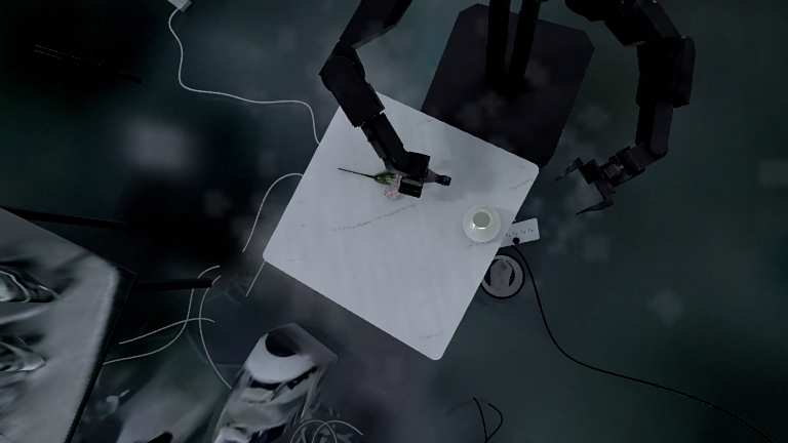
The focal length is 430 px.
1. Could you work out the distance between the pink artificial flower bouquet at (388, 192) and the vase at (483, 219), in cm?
Around 32 cm.
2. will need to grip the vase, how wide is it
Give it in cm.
Around 11 cm.
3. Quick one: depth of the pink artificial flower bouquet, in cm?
Around 142 cm.
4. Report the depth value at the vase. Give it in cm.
Around 135 cm.
